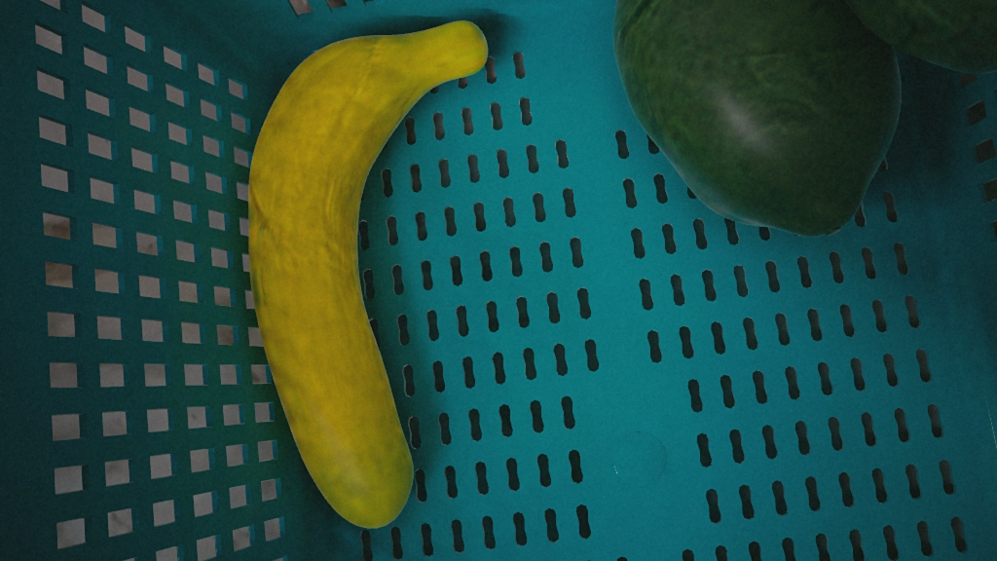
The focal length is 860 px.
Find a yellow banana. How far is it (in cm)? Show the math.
Position in the image: (302, 142)
Edge pixels: (306, 467), (382, 35)
Apparent size = √((382 − 306)² + (467 − 35)²) = 439 px
Physical size ≈ 12.1 cm
Depth = focal length × physical size ÷ apparent size = 860 × 12.1 ÷ 439 = 23.7 cm
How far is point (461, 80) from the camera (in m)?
0.27
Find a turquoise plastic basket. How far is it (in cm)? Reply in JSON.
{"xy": [941, 197], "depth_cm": 24.2}
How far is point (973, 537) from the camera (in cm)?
23.0
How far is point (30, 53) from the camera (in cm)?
18.2
